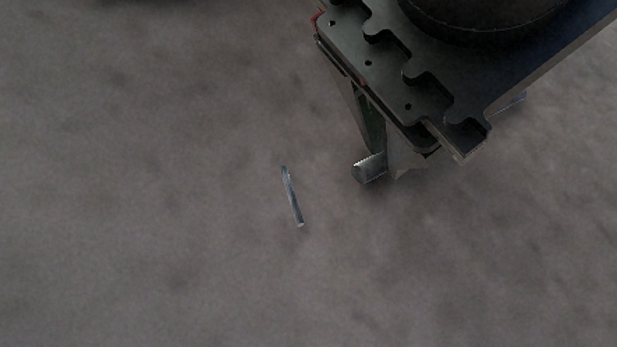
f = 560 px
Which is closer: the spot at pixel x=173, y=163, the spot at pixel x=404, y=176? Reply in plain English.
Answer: Between the spot at pixel x=173, y=163 and the spot at pixel x=404, y=176, the lens is nearest to the spot at pixel x=173, y=163.
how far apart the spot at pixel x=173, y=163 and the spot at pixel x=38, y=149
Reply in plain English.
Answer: Measured point to point, the spot at pixel x=173, y=163 and the spot at pixel x=38, y=149 are 0.050m apart.
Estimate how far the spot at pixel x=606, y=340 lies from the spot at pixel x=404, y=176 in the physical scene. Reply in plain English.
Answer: The actual distance between the spot at pixel x=404, y=176 and the spot at pixel x=606, y=340 is close to 0.120m.
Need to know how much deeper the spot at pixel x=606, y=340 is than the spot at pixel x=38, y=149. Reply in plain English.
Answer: Along the depth axis, the spot at pixel x=606, y=340 lies beyond the spot at pixel x=38, y=149 by 0.037m.
